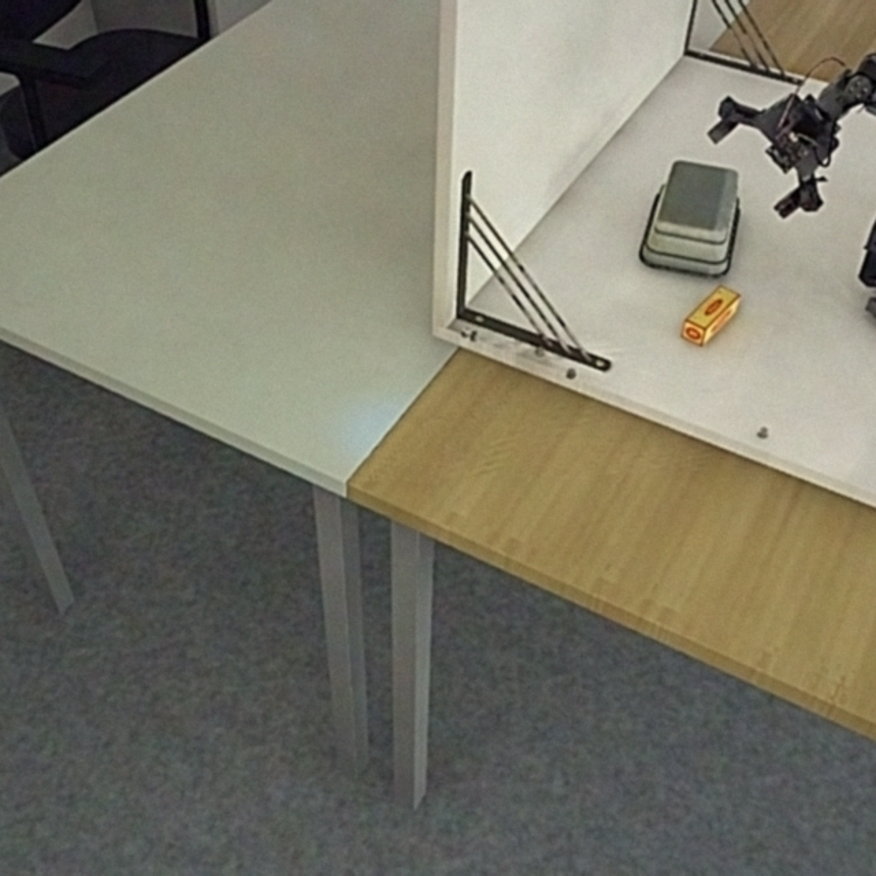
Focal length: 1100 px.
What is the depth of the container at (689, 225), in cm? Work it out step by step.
Real size ~ 11.0 cm
Edge pixels: (650, 210), (737, 227)
Apparent size = sqrt((737 - 650)**2 + (227 - 210)**2) = 89 px
Distance = focal length * real size / apparent size = 1100 * 11.0 / 89 = 136.0 cm
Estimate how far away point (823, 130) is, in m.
1.20
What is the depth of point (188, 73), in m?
1.69
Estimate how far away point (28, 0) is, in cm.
209.1
